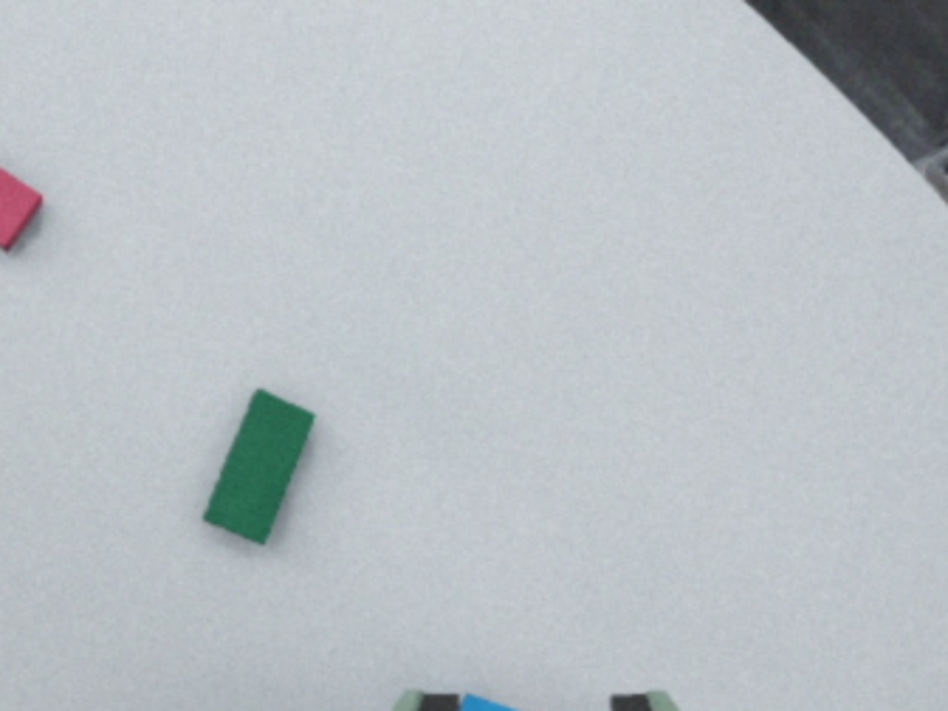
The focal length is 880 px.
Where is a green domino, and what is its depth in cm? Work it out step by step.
Location: (246, 475)
Endpoints: (232, 533), (285, 400)
Apparent span = √((285 - 232)² + (533 - 400)²) = 143 px
True span ≈ 4.4 cm
Distance = focal length · true span / apparent span = 880 · 4.4 / 143 = 27.1 cm
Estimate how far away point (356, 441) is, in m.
0.28
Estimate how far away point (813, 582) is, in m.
0.35
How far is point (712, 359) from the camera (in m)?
0.35
